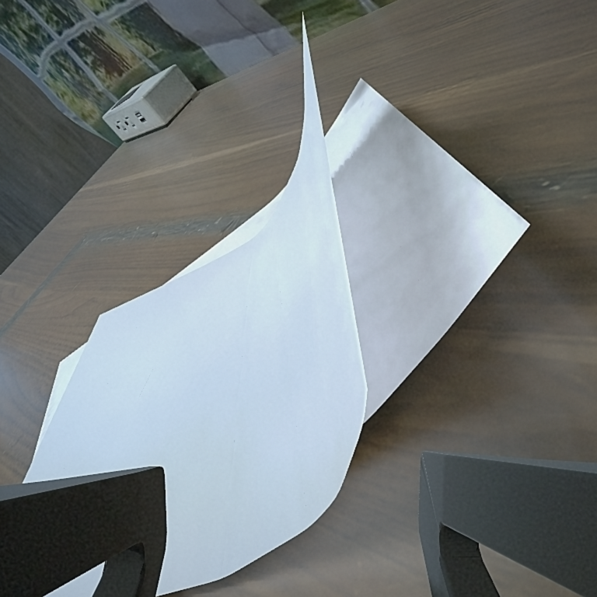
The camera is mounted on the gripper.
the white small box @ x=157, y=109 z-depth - 78.1 centimetres
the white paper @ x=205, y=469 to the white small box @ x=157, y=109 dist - 62.5 centimetres
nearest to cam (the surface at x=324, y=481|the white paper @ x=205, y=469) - the surface at x=324, y=481
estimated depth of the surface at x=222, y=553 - 21.8 centimetres
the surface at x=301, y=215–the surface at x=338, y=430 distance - 14.5 centimetres
